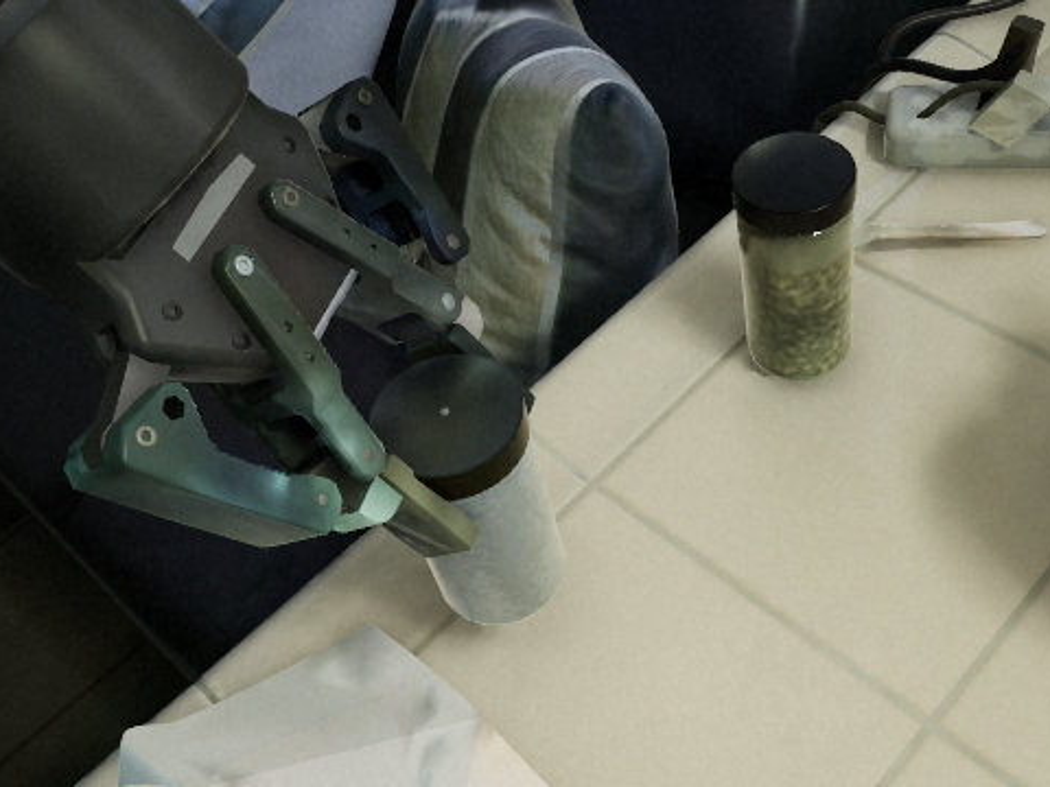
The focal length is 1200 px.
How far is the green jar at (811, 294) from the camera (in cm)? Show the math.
Physical size ≈ 4.1 cm
Edges: (744, 299), (852, 292)
Size in the image = √((852 − 744)² + (299 − 292)²) = 108 px
Depth = focal length × physical size ÷ size in the image = 1200 × 4.1 ÷ 108 = 45.6 cm
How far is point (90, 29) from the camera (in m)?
0.25
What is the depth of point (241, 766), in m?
0.41
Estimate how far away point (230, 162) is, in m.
0.30
